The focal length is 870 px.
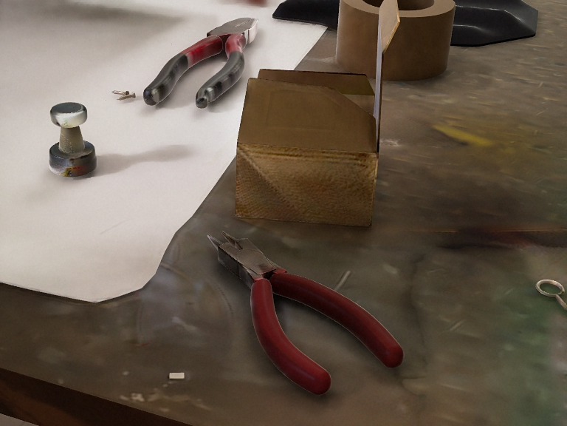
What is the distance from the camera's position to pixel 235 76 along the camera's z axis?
23.81 inches

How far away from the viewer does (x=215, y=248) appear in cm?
43.4

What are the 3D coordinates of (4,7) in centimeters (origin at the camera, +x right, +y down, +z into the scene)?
(-23.8, -17.5, 74.4)

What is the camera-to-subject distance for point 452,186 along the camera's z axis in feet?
1.64

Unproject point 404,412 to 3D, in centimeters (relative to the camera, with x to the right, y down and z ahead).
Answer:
(4.7, 7.7, 33.9)

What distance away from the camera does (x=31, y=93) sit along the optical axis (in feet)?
1.93

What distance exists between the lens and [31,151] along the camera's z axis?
20.27 inches

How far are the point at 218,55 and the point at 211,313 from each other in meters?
0.32

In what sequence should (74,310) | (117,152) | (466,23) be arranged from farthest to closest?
(466,23) > (117,152) > (74,310)

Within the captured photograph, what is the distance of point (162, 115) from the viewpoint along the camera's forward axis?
0.57m

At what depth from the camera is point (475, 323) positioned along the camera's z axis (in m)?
0.39

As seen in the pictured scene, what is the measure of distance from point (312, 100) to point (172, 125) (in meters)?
0.14

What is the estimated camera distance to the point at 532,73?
658 mm

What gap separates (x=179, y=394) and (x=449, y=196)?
21.4cm

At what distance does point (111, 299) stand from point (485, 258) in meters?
0.18

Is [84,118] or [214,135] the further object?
[214,135]

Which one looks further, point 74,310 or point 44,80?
point 44,80
